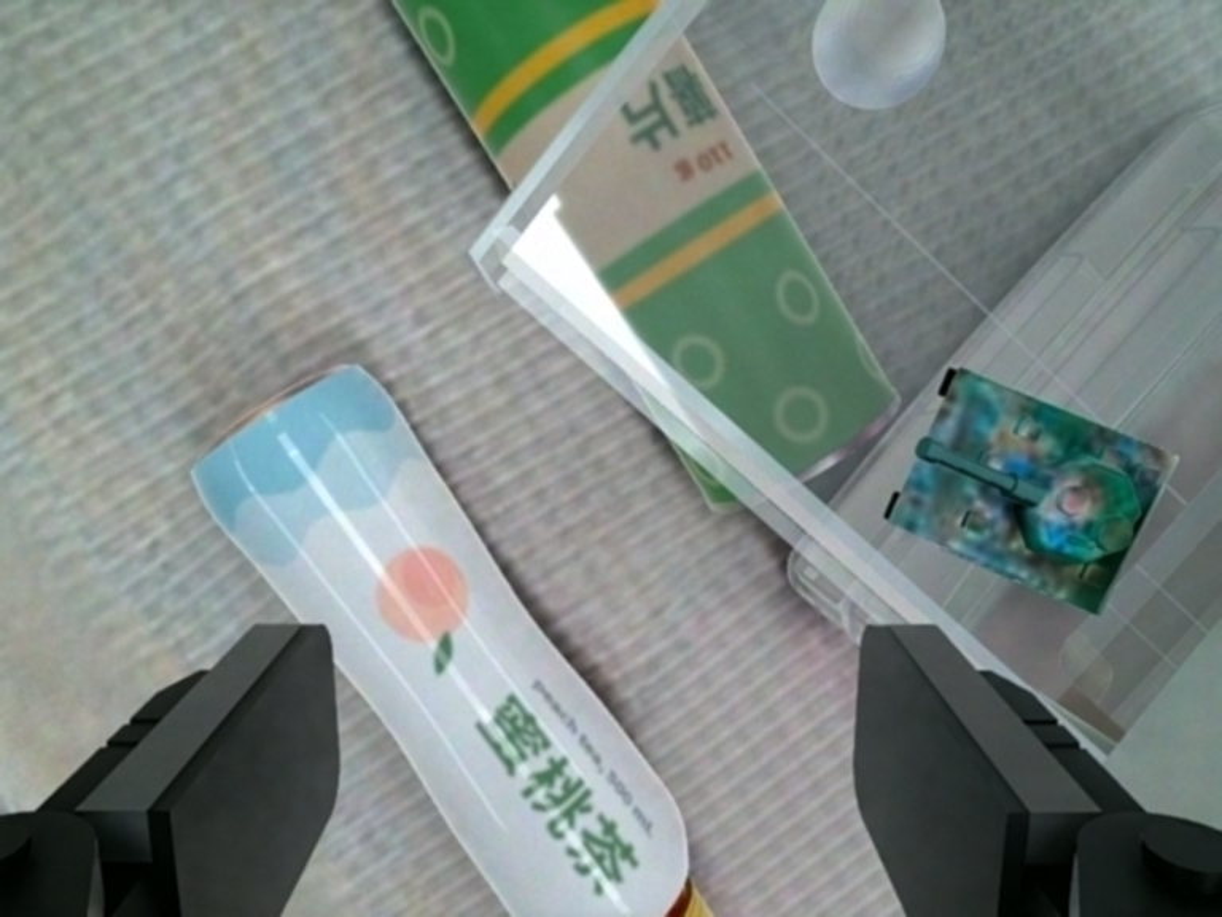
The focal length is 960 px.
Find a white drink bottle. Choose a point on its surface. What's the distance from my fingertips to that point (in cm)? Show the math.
Where the fingertips would meet: at (595, 716), depth ≈ 10.2 cm
White drink bottle: at (350, 553), depth ≈ 26.5 cm
Forward = object depth − fingertip depth = 26.5 − 10.2 = 16.3 cm
Right of the fingertips ≈ -7.0 cm
Down from the fingertips ≈ -0.1 cm
Straight-line distance = √(forward² + right² + down²) = √(16.3² + (-7.0)² + (-0.1)²) = 17.7 cm
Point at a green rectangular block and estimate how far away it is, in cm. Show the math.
Location: (1011, 518)
Opposite edges: (993, 573), (1065, 409)
Span in the image = √((1065 − 993)² + (573 − 409)²) = 179 px
Actual span ≈ 3.4 cm
Depth = focal length × actual span / span in the image = 960 × 3.4 / 179 = 18.2 cm
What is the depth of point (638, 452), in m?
0.329
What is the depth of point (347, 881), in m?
0.336
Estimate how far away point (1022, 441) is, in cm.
18.2
